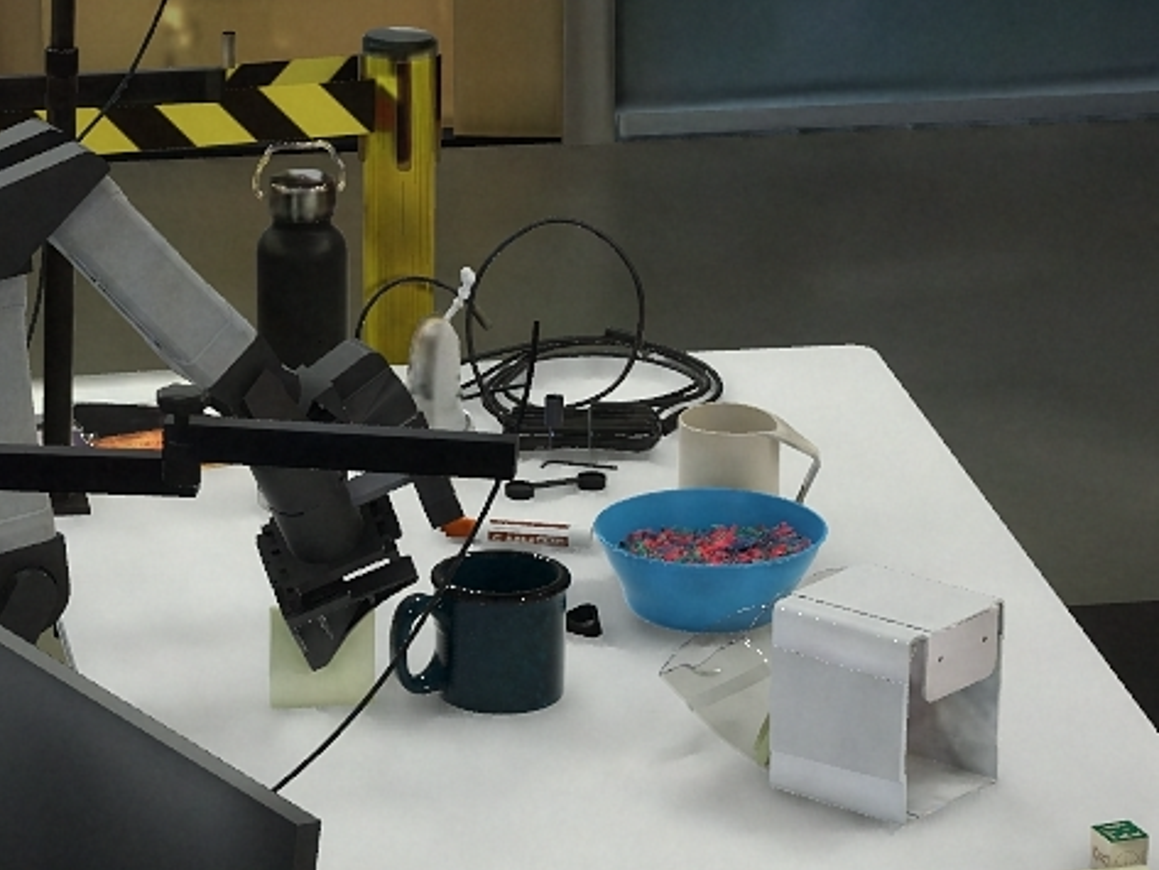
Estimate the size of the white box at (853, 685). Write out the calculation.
Physical size ≈ 22.7 cm
Edges: (688, 640), (999, 725)
Apparent size = √((999 - 688)² + (725 - 640)²) = 322 px
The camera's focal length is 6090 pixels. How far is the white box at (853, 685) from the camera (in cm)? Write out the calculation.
Distance = focal length · physical size / apparent size = 6090 · 22.7 / 322 = 429.3 cm
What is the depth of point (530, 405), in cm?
496.9
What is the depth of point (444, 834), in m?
4.21
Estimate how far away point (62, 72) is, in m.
4.71
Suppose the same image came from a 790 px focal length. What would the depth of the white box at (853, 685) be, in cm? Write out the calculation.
Distance = focal length · physical size / apparent size = 790 · 22.7 / 322 = 55.7 cm
